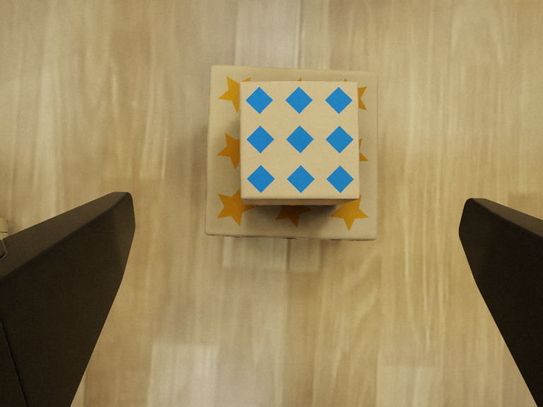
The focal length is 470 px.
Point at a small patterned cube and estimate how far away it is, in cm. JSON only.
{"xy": [276, 128], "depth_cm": 11.5}
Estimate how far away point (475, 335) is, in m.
0.20
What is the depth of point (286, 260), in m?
0.20
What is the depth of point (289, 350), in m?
0.20
